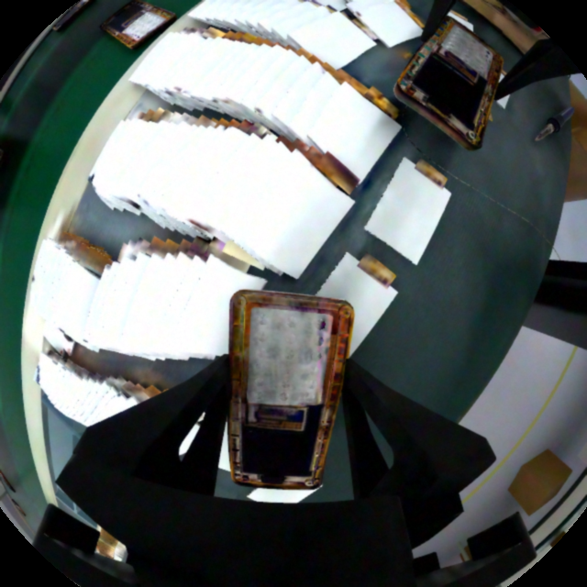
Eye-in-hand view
between the spot at pixel <277, 324> and the white rectangular panel at <402, 215> which is further from camera
Use a full sentence.
=> Between the spot at pixel <277, 324> and the white rectangular panel at <402, 215>, the greater distance from the camera belongs to the white rectangular panel at <402, 215>.
Can you tell how far the orange phone case at <287, 350> is from the camera? Round it. Use a full sentence.
=> Looking through the camera, the orange phone case at <287, 350> is about 0.11 m away.
Can you tell how far the spot at pixel <407, 158> is from the camera? Round it. Use a full sentence.
=> The spot at pixel <407, 158> sits 0.14 m from the camera.
Do you think the spot at pixel <561, 323> or the spot at pixel <249, 125> is closer to the camera? Use a full sentence.
=> Checking the spot at pixel <561, 323> against the spot at pixel <249, 125>, the one with less depth is the spot at pixel <249, 125>.
As seen in the photo, which lies farther from the camera: the spot at pixel <244, 374> or the spot at pixel <509, 293>? Use a full sentence.
=> Of the two, the spot at pixel <244, 374> and the spot at pixel <509, 293>, the farther is the spot at pixel <509, 293>.
